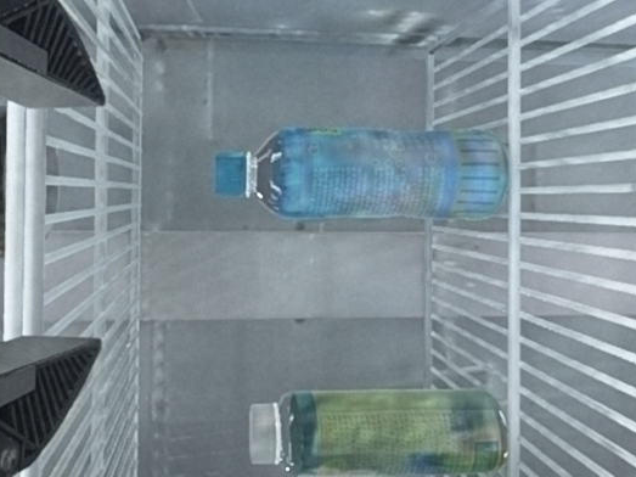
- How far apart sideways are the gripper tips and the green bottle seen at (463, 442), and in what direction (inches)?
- right 6.5 in
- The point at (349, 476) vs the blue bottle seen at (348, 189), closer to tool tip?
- the blue bottle seen at (348, 189)
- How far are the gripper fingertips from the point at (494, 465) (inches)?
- approx. 13.9 in
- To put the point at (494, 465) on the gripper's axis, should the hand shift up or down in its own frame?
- down
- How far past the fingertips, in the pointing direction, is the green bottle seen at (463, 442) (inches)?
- approx. 9.4 in
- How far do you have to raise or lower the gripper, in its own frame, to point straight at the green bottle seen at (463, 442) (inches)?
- down 5.8 in
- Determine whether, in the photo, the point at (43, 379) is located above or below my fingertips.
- below
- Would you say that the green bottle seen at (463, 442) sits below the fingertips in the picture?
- yes
